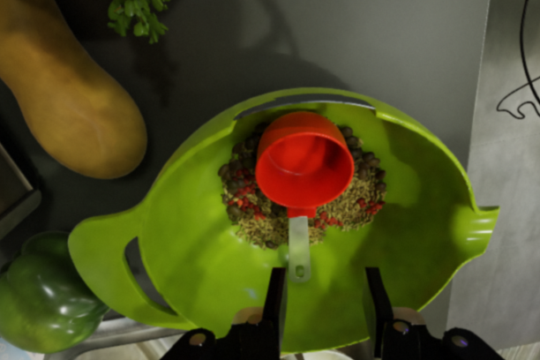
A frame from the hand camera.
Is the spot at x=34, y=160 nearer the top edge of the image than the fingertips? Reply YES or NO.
YES
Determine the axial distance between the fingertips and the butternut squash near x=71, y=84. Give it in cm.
3.9cm
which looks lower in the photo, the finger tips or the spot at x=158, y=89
The finger tips
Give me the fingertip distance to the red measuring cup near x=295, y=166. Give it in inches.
3.8in
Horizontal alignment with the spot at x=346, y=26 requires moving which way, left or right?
Right
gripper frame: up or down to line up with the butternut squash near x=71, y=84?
Up
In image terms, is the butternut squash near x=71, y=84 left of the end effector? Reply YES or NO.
YES
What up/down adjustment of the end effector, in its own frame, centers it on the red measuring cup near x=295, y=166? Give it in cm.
Up: 3.2cm
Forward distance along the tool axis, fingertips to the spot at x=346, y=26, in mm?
96mm
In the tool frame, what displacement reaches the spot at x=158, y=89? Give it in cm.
Left: 10.7cm, then up: 8.4cm, then forward: 8.9cm
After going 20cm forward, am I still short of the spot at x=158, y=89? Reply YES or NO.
NO
